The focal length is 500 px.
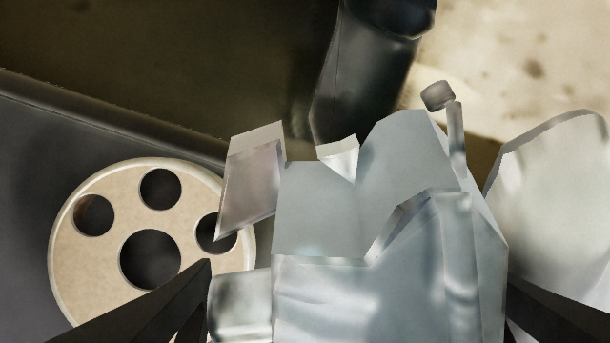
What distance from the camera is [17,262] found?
0.920 feet

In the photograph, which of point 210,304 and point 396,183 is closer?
point 396,183

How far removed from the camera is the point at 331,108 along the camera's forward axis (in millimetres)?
443

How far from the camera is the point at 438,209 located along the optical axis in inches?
4.81

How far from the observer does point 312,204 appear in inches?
5.82

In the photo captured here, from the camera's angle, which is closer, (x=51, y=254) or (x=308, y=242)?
(x=308, y=242)

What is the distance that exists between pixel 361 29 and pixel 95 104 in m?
0.248

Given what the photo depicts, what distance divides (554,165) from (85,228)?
0.783 feet

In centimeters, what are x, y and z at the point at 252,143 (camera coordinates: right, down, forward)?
(-1.8, -1.0, 17.1)

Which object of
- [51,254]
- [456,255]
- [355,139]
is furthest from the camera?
[51,254]

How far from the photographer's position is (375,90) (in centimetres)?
44.4

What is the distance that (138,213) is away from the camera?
0.252 meters

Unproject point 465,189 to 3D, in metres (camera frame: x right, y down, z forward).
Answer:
(0.041, 0.004, 0.128)

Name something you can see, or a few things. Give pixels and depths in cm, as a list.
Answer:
- beige disc (91, 282): 25.2 cm

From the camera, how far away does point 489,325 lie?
12.1cm

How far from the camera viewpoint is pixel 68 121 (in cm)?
28.1

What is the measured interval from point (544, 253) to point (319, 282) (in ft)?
0.236

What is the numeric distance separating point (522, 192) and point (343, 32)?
31.7 centimetres
